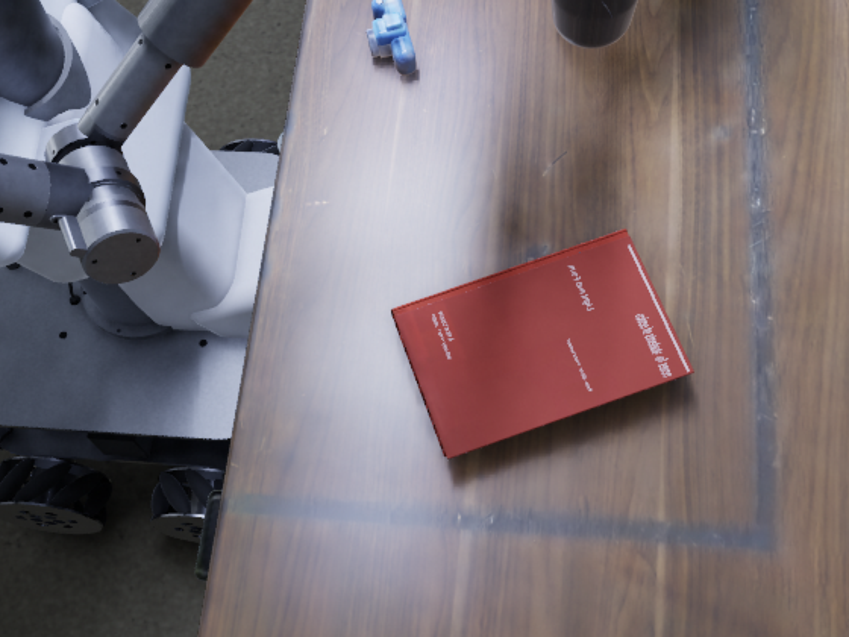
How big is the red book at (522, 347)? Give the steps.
Physical span ≈ 23.7 cm
Edge pixels: (416, 385), (659, 299)
Span in the image = √((659 − 416)² + (385 − 299)²) = 258 px
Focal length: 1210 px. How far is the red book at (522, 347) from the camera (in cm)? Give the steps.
Depth = focal length × physical span ÷ span in the image = 1210 × 23.7 ÷ 258 = 111.2 cm
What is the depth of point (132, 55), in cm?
91.3
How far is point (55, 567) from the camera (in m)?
2.00
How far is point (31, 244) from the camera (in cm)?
147.9
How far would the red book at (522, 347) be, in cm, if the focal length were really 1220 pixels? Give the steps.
Depth = focal length × physical span ÷ span in the image = 1220 × 23.7 ÷ 258 = 112.1 cm
